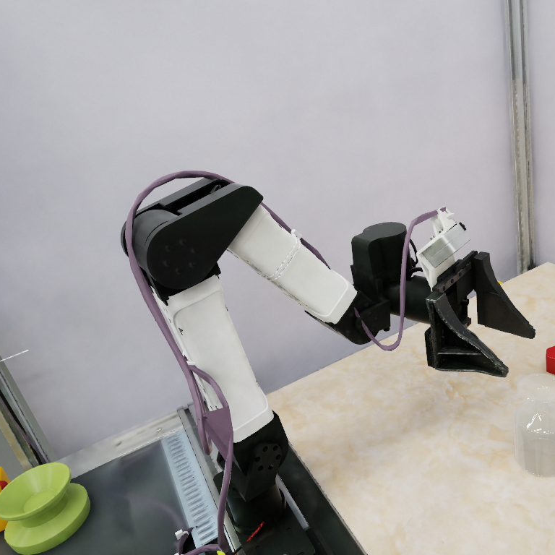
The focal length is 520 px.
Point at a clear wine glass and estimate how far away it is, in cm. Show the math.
Location: (551, 428)
Endpoints: (541, 373), (541, 476)
Size in the image = 476 − 373 = 103 px
Actual size ≈ 12.8 cm
Depth = focal length × actual size / size in the image = 520 × 12.8 / 103 = 64.6 cm
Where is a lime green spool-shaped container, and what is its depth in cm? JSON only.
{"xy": [30, 502], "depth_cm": 69.9}
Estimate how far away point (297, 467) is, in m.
0.781
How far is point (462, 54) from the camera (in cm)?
99.2
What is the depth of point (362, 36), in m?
0.884
